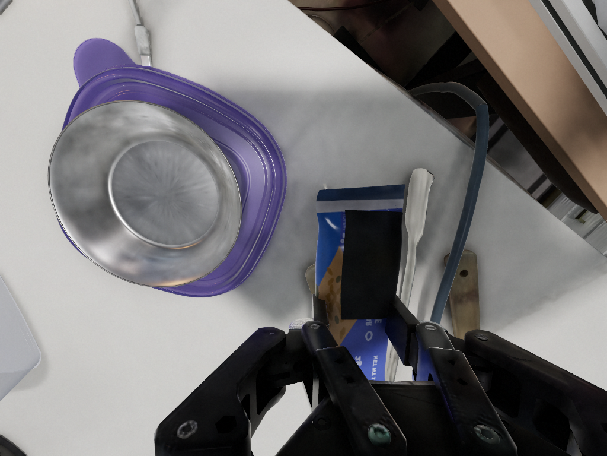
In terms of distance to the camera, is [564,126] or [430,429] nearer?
[430,429]

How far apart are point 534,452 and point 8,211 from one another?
347 millimetres

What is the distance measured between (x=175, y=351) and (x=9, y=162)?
21.1 centimetres

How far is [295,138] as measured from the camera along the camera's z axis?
20.8 centimetres

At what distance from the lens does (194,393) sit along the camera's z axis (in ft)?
0.262

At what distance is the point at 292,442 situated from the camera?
0.069 meters

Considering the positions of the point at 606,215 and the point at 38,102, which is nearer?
the point at 38,102

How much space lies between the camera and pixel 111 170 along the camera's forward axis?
0.209 meters

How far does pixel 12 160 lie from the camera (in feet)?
0.695

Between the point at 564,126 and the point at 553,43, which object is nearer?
the point at 553,43

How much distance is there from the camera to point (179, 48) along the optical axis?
0.189 meters

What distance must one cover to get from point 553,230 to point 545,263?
0.031m

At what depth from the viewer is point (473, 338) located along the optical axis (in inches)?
4.38

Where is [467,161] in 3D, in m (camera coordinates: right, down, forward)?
(0.130, -0.052, 0.215)

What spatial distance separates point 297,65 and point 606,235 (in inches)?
44.26

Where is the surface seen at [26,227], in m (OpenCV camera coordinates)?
(-0.234, 0.000, 0.230)

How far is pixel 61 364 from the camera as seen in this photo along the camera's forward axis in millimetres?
276
